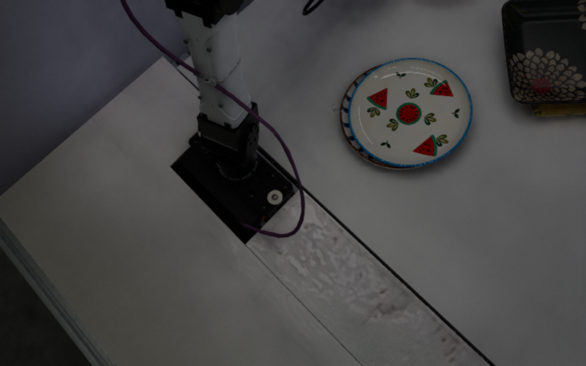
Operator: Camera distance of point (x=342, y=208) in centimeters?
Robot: Point (x=342, y=208) appears at a camera distance of 88.7 centimetres.
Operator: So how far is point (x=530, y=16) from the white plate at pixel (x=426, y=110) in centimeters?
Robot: Point (x=530, y=16) and the white plate at pixel (x=426, y=110) sit about 24.1 centimetres from each other.
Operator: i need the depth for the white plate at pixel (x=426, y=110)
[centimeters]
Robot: Looking through the camera, the white plate at pixel (x=426, y=110) is about 90.6 centimetres away.
